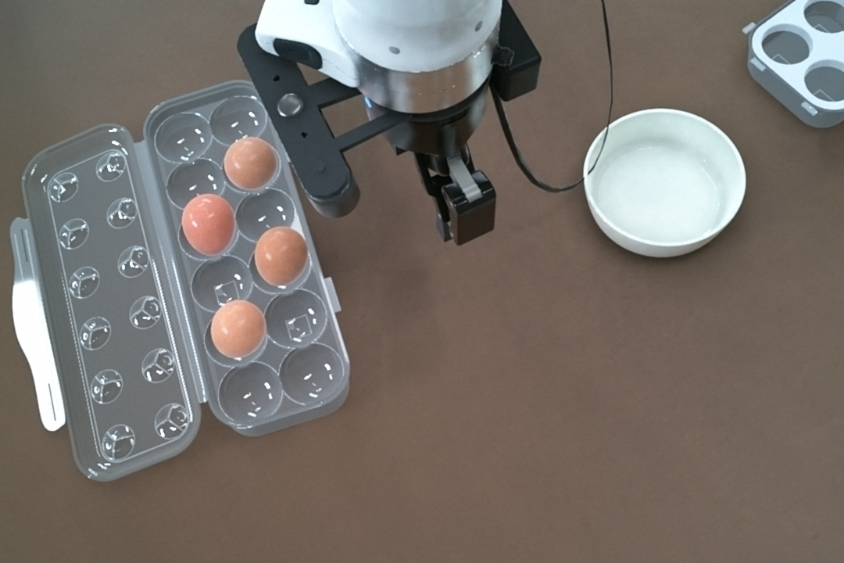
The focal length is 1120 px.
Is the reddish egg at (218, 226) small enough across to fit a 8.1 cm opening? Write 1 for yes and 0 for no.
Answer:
1
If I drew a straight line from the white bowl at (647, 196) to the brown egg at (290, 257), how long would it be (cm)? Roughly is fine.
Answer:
29 cm
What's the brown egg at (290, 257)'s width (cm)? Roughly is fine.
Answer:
4 cm
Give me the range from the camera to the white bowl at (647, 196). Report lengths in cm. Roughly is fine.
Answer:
88 cm
